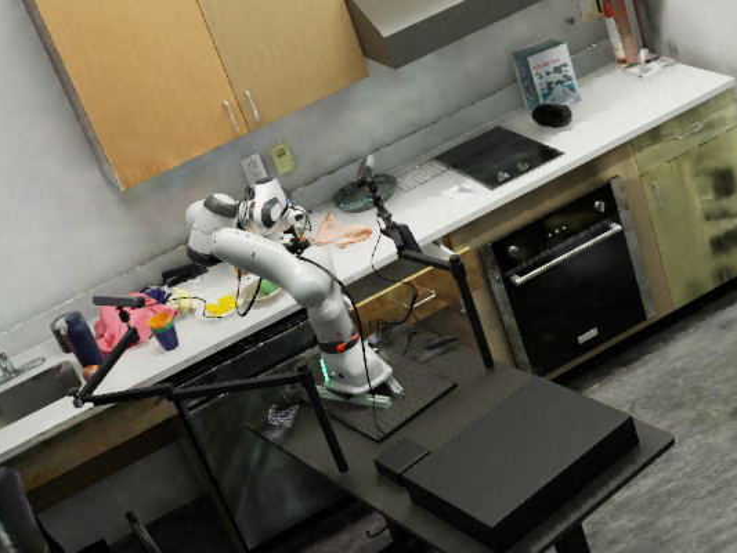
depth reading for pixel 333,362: 3.7 m
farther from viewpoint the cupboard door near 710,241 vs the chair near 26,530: the cupboard door
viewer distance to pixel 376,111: 4.7 m
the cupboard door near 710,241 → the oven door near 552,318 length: 0.7 m
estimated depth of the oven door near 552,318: 4.5 m
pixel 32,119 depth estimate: 4.2 m
